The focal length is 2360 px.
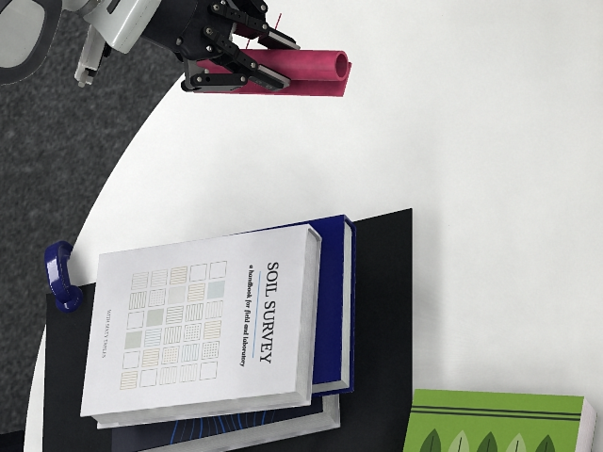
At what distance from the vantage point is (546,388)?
89.79 inches

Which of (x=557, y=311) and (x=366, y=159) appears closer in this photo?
(x=557, y=311)

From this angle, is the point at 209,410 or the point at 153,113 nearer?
the point at 209,410

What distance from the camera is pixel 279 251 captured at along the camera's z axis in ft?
7.656

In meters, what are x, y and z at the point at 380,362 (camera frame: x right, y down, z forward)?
(0.079, 0.137, 2.368)

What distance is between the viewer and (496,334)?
232.9 cm

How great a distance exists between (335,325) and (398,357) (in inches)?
3.44

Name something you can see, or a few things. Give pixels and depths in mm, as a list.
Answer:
- blue book [325, 378]: 2290 mm
- white book [257, 334]: 2299 mm
- blue curved handle [59, 270]: 2546 mm

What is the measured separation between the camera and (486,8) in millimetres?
2501

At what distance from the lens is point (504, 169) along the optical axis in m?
2.406

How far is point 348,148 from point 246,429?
33.3 centimetres

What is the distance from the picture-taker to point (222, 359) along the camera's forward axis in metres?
2.303

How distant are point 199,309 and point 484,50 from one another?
42.0cm

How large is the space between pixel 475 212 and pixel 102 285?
387 mm

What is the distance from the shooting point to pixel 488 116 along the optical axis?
244.2 cm

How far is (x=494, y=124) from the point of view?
2435mm

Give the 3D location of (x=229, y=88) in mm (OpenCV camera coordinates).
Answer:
(-69, -131, 2246)

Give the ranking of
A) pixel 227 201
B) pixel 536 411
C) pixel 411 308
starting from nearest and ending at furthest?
pixel 536 411 → pixel 411 308 → pixel 227 201
